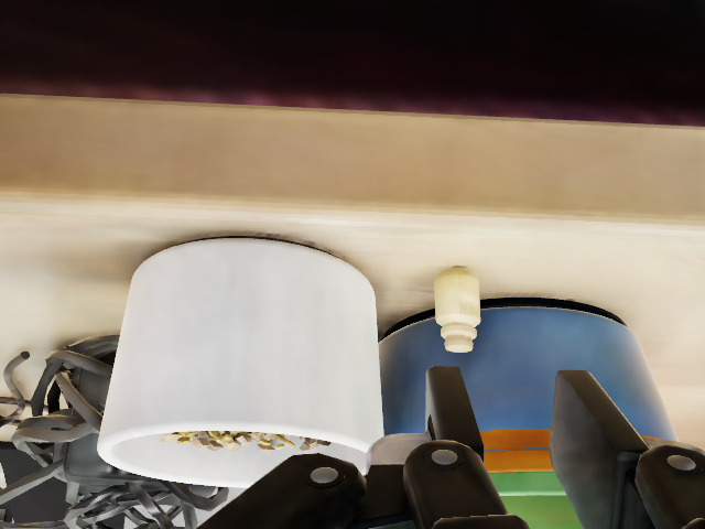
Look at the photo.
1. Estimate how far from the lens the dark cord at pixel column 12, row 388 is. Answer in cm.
33.6
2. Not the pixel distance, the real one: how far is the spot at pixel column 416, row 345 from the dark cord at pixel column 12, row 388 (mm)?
190
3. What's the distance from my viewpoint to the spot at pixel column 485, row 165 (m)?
0.217
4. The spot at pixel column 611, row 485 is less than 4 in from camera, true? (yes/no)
no
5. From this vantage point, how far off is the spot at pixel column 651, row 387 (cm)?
24.8
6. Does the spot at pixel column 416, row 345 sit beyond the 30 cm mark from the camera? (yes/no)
no
